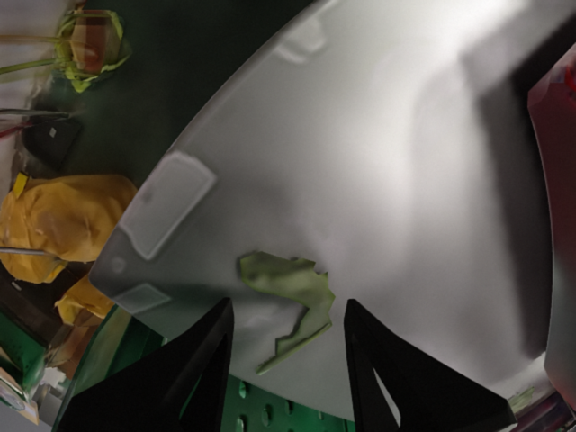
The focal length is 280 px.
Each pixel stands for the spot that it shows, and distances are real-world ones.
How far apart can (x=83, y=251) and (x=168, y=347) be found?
96.5cm

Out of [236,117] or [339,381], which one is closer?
[236,117]

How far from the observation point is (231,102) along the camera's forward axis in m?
0.086

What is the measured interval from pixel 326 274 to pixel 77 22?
1213 mm

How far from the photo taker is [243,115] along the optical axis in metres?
0.089

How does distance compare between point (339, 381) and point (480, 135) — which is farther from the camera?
point (339, 381)

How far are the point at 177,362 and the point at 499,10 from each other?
0.539 feet

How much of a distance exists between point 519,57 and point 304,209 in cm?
11.7

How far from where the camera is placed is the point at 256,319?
0.432 ft

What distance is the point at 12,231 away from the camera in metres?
0.720

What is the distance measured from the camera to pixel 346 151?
0.095 meters

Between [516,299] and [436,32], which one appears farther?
[516,299]

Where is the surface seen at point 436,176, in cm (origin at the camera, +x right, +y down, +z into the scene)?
(6.0, -1.6, 9.9)

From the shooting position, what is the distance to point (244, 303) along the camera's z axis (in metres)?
0.127

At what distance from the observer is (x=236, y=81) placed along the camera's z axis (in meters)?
0.083

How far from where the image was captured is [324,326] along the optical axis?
13.0 cm

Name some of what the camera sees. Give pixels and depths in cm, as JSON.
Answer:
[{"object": "leaf scrap", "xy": [299, 272], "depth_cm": 11.4}]

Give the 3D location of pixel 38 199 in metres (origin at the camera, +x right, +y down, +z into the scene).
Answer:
(-0.894, -0.060, 0.702)
